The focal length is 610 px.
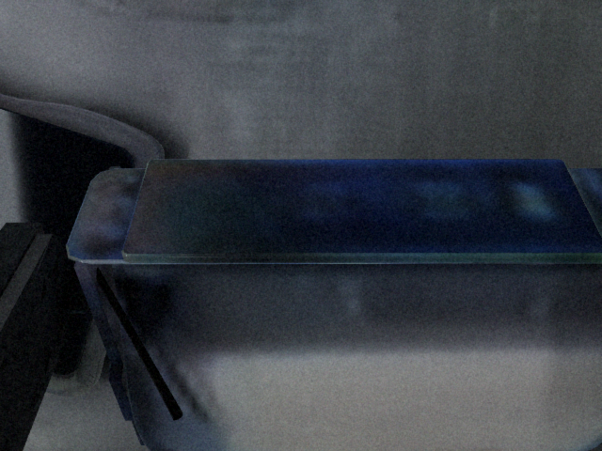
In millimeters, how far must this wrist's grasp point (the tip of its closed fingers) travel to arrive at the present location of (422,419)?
22

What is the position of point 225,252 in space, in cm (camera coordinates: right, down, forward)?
(-0.8, 0.3, 6.6)

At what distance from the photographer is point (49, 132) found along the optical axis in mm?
161

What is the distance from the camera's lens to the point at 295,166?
0.077 m

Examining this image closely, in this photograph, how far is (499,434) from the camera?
0.282 feet

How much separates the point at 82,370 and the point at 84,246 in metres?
0.121

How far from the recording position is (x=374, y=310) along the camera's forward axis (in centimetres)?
7.6

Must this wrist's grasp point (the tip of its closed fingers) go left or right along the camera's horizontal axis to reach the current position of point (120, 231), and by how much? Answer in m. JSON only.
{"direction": "left", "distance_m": 0.028}

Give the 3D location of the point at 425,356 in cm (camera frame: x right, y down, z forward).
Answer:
(1.6, 1.7, 7.8)

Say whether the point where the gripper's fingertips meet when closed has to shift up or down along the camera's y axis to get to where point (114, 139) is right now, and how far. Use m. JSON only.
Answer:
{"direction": "up", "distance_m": 0.029}

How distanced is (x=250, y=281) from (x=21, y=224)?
1.18 inches

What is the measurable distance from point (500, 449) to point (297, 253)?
0.161 feet

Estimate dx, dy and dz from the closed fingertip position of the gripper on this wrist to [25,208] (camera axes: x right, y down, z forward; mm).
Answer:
(-81, -11, 84)

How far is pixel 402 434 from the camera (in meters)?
0.085

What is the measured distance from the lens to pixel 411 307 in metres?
0.075

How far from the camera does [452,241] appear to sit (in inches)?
2.67

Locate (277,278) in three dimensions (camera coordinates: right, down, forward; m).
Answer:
(-0.003, 0.006, 0.074)

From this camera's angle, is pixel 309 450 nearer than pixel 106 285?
No

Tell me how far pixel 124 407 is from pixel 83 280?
24 mm

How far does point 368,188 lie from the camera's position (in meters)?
0.074

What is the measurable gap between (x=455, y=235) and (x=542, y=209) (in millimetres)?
12

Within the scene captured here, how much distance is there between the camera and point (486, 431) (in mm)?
85
